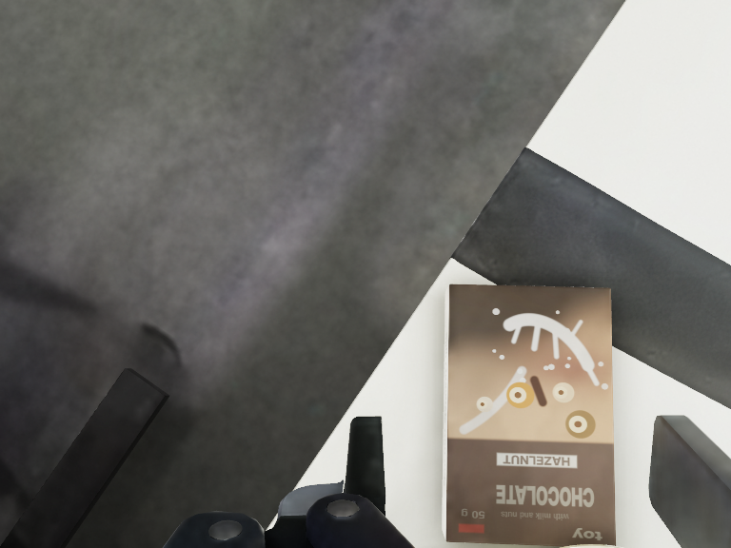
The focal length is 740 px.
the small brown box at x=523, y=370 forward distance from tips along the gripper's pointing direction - 0.051 m
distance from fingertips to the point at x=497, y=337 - 0.056 m
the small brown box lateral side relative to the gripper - Right
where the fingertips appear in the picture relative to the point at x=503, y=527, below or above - Above
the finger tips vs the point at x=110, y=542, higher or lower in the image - Higher
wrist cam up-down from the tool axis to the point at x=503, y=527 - 0.043 m down
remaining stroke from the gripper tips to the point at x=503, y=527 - 0.035 m
